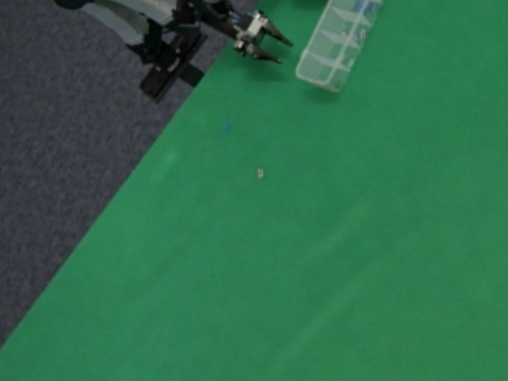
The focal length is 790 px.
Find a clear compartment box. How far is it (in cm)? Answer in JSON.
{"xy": [347, 3], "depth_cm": 161.6}
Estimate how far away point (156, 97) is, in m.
1.937
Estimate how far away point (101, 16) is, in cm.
174.4
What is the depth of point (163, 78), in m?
1.934
